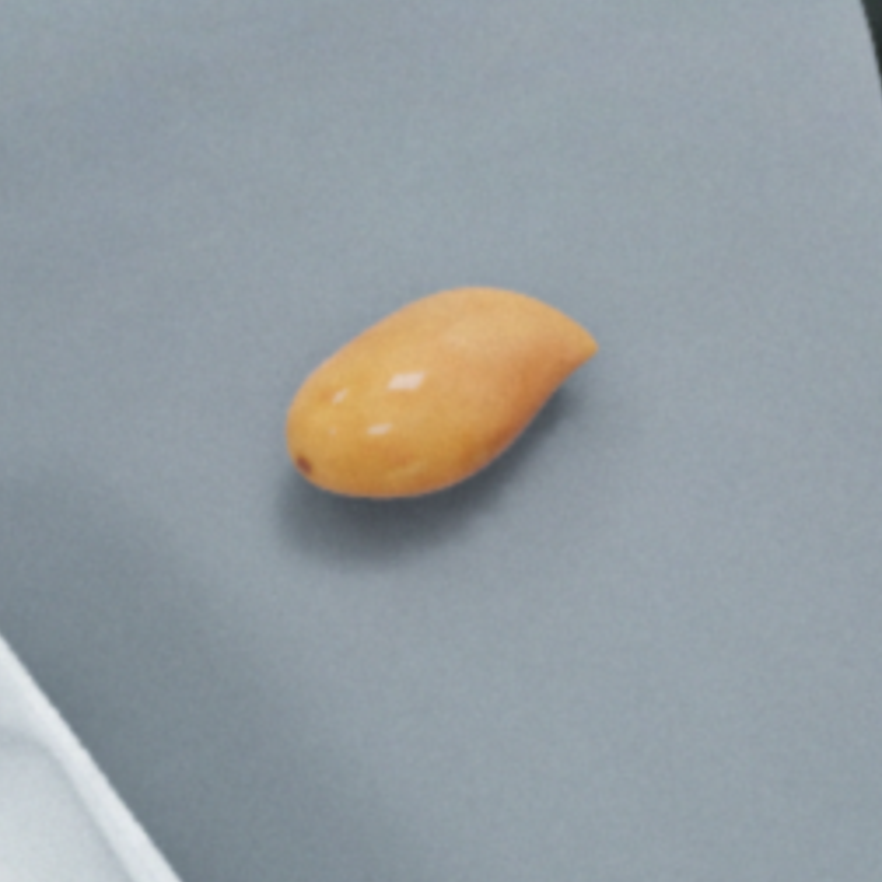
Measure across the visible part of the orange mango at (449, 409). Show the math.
Real span ≈ 6.2 cm
Edge pixels: (369, 329), (496, 456)
Span in the image = √((496 − 369)² + (456 − 329)²) = 180 px
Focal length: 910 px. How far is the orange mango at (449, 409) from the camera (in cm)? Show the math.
Distance from the camera = focal length × real span ÷ span in the image = 910 × 6.2 ÷ 180 = 31.3 cm
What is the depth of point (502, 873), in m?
0.262
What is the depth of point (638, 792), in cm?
27.7
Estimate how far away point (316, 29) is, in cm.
52.2
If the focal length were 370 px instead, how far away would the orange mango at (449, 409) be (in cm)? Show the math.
Distance from the camera = focal length × real span ÷ span in the image = 370 × 6.2 ÷ 180 = 12.7 cm
